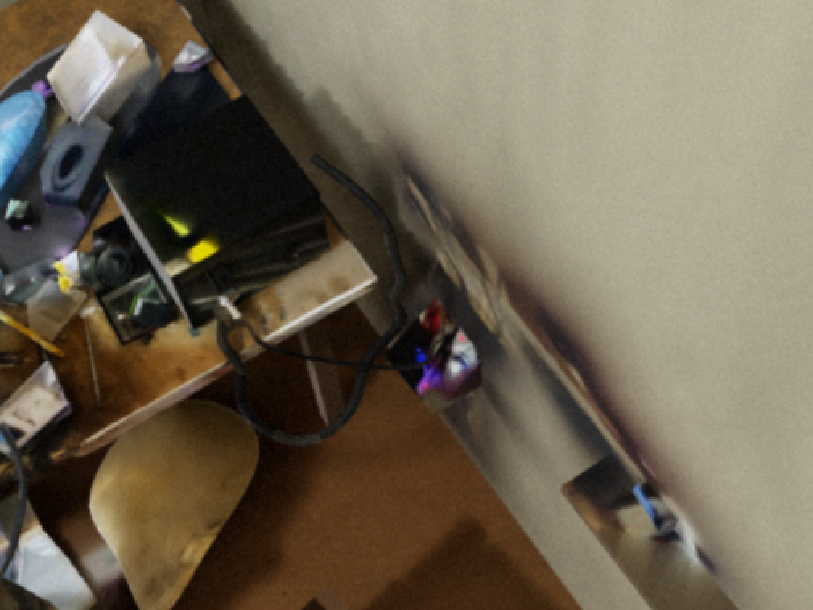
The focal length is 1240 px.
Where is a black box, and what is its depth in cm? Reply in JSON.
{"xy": [197, 190], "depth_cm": 141.5}
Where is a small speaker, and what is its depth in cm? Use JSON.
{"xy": [86, 163], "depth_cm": 156.4}
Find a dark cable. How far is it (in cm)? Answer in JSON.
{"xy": [245, 409], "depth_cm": 147.2}
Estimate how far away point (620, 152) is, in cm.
98.6
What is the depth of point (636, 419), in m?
1.276
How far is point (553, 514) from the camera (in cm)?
179.3
